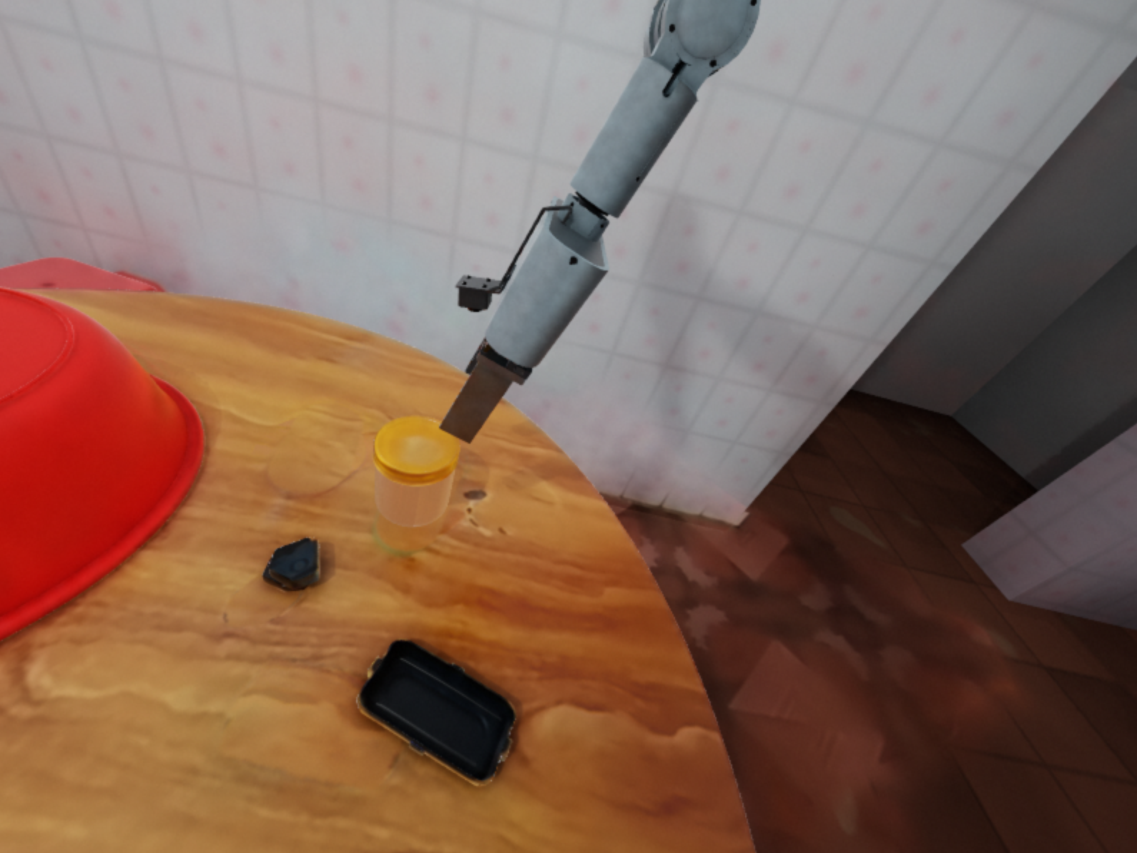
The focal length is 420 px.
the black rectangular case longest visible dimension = 120 millimeters
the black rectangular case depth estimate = 331 millimeters
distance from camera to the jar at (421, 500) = 426 millimeters
